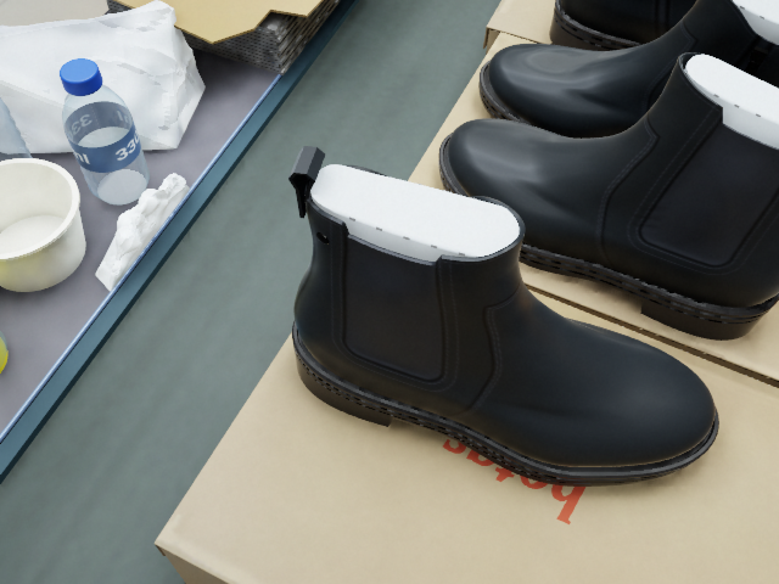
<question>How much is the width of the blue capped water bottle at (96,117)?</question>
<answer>around 56 mm</answer>
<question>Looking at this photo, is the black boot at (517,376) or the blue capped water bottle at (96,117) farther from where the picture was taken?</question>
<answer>the blue capped water bottle</answer>
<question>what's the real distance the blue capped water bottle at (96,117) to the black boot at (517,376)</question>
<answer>around 418 mm</answer>
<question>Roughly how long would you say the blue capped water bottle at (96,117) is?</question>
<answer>around 136 mm</answer>
